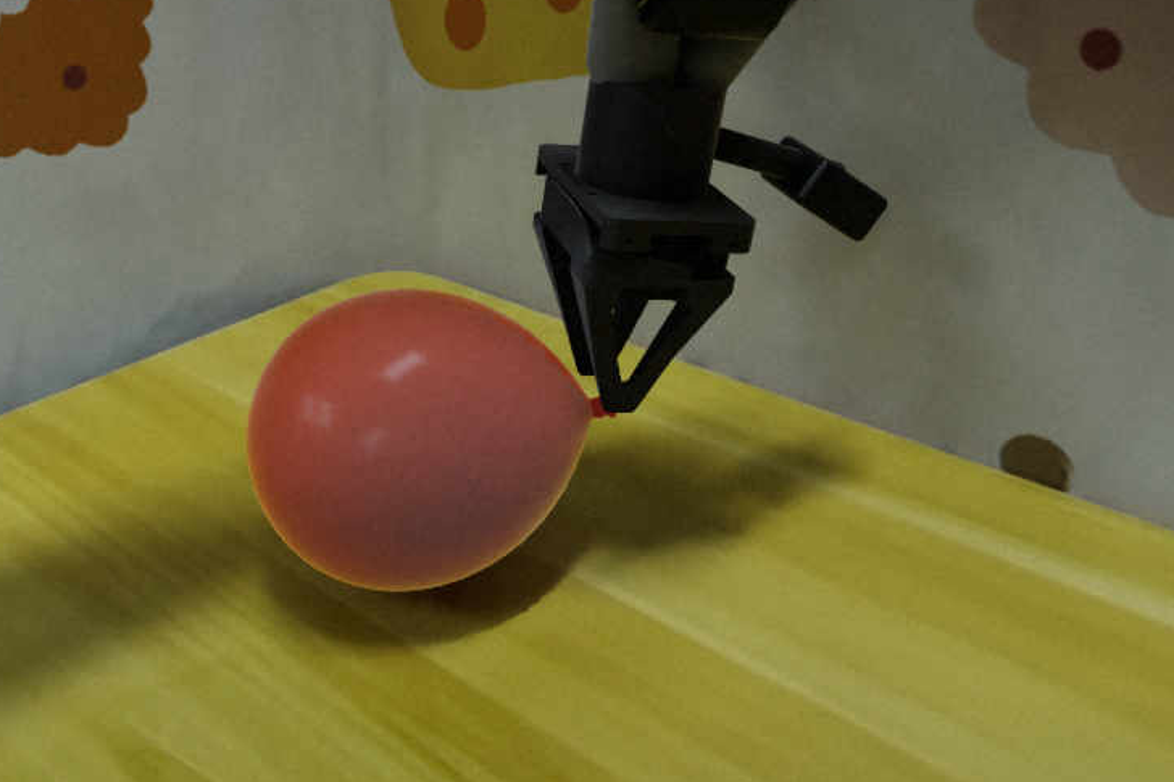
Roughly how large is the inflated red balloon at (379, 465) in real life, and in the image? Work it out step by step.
Real size ≈ 13.4 cm
Endpoints: (295, 552), (519, 322)
Size in the image = √((519 - 295)² + (552 - 322)²) = 321 px
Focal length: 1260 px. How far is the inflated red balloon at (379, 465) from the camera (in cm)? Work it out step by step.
Depth = focal length · real size / size in the image = 1260 · 13.4 / 321 = 52.6 cm
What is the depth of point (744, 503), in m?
0.618
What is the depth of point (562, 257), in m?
0.567
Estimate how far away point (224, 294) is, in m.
0.833
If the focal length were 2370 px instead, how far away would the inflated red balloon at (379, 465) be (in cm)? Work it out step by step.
Depth = focal length · real size / size in the image = 2370 · 13.4 / 321 = 98.9 cm
